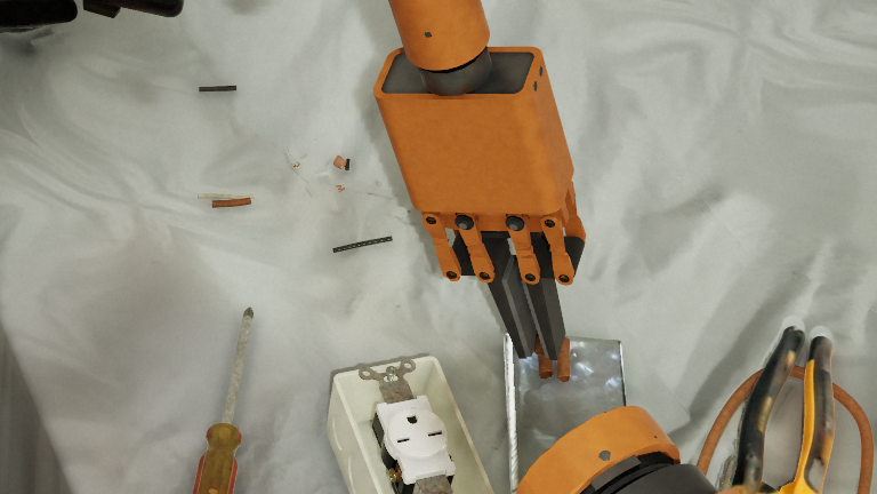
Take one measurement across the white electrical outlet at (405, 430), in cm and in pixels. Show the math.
Physical span ≈ 3.8 cm
Edge pixels: (377, 438), (441, 421)
Span in pixels = √((441 - 377)² + (438 - 421)²) = 66 px
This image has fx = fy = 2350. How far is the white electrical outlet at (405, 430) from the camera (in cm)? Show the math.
Distance from the camera = focal length × physical span / span in pixels = 2350 × 3.8 / 66 = 135.3 cm
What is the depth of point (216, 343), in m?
1.33
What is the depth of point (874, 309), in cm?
143.4
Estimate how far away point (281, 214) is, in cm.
140.3
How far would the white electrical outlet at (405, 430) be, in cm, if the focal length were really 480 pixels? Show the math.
Distance from the camera = focal length × physical span / span in pixels = 480 × 3.8 / 66 = 27.6 cm
